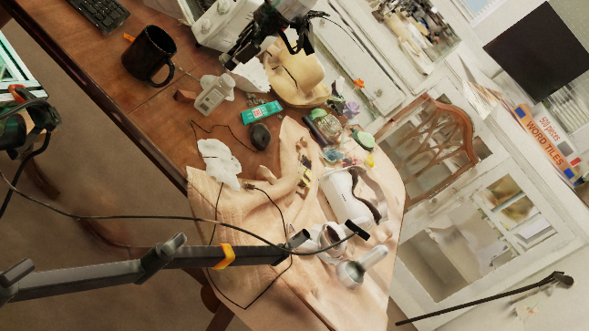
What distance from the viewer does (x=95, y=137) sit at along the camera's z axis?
2.351 metres

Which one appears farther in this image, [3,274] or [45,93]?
[45,93]

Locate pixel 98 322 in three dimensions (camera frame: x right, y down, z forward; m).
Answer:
(-0.596, 0.478, 1.850)

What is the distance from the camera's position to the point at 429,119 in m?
2.945

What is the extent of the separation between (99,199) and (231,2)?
3.178ft

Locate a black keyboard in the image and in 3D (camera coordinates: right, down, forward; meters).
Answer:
(109, 15), at (-0.415, -0.338, 1.378)

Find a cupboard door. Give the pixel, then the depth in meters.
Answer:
(475, 195), 3.032 meters

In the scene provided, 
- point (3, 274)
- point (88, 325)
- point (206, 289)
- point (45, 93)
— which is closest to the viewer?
point (3, 274)

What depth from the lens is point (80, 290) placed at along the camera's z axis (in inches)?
24.55

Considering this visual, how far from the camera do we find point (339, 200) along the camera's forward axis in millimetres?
1620

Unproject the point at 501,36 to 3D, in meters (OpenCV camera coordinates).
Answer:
(0.936, -0.582, 2.798)

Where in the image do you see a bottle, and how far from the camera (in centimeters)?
(221,89), 141.7 centimeters

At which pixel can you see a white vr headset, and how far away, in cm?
(341, 194), 162.3 cm

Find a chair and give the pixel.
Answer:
(466, 125)

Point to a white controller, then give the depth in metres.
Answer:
[354, 272], 1.450 metres

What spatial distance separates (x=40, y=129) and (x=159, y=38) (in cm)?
43.2

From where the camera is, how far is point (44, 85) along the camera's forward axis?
2.315m

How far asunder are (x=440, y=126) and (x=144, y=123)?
6.393 feet

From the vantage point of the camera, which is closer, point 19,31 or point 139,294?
point 139,294

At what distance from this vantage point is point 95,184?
2196mm

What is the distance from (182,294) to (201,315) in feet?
0.322

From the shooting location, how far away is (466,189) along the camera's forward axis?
303.8 centimetres

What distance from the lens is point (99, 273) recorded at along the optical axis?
2.061 ft
